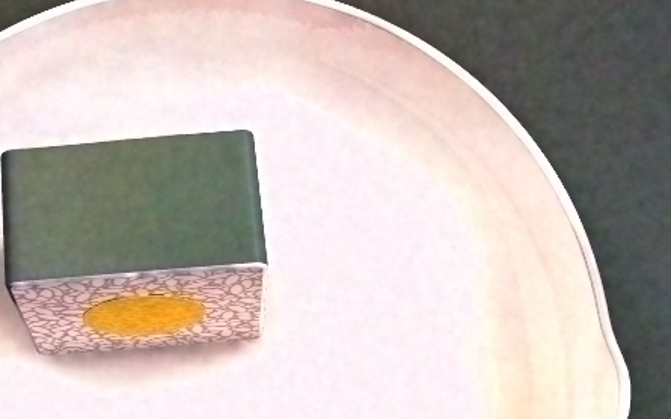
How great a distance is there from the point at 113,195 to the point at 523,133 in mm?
62

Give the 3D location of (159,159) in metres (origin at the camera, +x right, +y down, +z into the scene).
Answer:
(-0.025, -0.007, 0.159)

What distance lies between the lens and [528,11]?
0.728 feet

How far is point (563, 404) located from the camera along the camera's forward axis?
0.173 metres

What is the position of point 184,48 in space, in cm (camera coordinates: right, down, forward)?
(-2.5, -2.7, 19.1)

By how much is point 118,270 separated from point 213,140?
0.076 ft

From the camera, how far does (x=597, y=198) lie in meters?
0.207

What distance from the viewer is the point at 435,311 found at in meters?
0.192

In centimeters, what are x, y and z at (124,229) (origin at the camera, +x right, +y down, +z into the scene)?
(-2.9, 0.3, 15.4)

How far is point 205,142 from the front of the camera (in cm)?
16.0

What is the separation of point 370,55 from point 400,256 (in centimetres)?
3.4

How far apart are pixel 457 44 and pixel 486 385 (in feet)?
0.219

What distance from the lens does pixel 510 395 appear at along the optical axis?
0.598ft

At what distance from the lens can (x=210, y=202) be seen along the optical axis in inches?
6.18

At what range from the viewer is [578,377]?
6.69 inches

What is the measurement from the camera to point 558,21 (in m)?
0.221

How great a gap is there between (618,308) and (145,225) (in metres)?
0.087

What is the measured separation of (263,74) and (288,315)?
0.135ft
